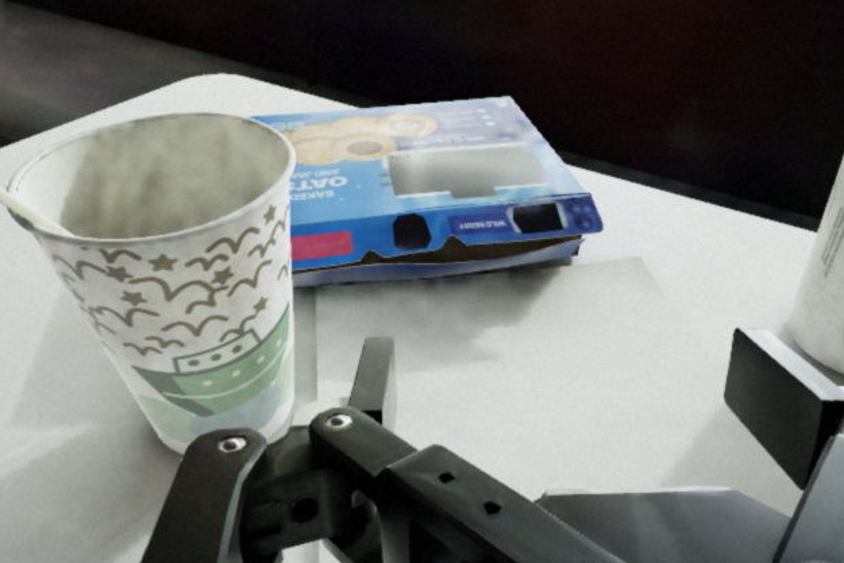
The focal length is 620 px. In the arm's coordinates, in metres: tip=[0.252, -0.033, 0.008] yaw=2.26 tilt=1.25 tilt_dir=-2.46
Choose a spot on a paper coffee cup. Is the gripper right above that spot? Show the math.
Paper coffee cup: at (162, 289)
Where the gripper would land: (518, 517)
Error right in the image ≈ -0.113 m
Error up in the image ≈ 0.019 m
Image right, in the arm's axes = (cos(yaw), sin(yaw)) = (cos(2.26), sin(2.26)) = (-0.636, 0.772)
Image up, in the arm's axes = (-sin(yaw), cos(yaw)) = (-0.772, -0.636)
Move = error right × image right + error up × image up = -0.113 × (-0.636, 0.772) + 0.019 × (-0.772, -0.636) = (0.057, -0.099) m
Target = tip + move = (0.252, -0.033) + (0.057, -0.099) = (0.309, -0.132) m
Length of the move = √(0.057² + (-0.099)²) = 0.114 m
Lined up (within 0.02 m)? 0.114 ≥ 0.02, so no
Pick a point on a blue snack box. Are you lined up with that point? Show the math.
Blue snack box: at (443, 157)
Where the gripper would land: (518, 517)
Error right in the image ≈ -0.022 m
Error up in the image ≈ 0.210 m
Image right, in the arm's axes = (cos(yaw), sin(yaw)) = (cos(2.26), sin(2.26)) = (-0.636, 0.772)
Image up, in the arm's axes = (-sin(yaw), cos(yaw)) = (-0.772, -0.636)
Move = error right × image right + error up × image up = -0.022 × (-0.636, 0.772) + 0.210 × (-0.772, -0.636) = (-0.148, -0.151) m
Target = tip + move = (0.252, -0.033) + (-0.148, -0.151) = (0.104, -0.184) m
Length of the move = √((-0.148)² + (-0.151)²) = 0.211 m
Lined up (within 0.02 m)? 0.211 ≥ 0.02, so no
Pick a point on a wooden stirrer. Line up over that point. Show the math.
Wooden stirrer: at (38, 216)
Where the gripper would land: (518, 517)
Error right in the image ≈ -0.143 m
Error up in the image ≈ 0.025 m
Image right, in the arm's axes = (cos(yaw), sin(yaw)) = (cos(2.26), sin(2.26)) = (-0.636, 0.772)
Image up, in the arm's axes = (-sin(yaw), cos(yaw)) = (-0.772, -0.636)
Move = error right × image right + error up × image up = -0.143 × (-0.636, 0.772) + 0.025 × (-0.772, -0.636) = (0.072, -0.126) m
Target = tip + move = (0.252, -0.033) + (0.072, -0.126) = (0.324, -0.159) m
Length of the move = √(0.072² + (-0.126)²) = 0.145 m
Lined up already (within 0.02 m)? 0.145 ≥ 0.02, so no
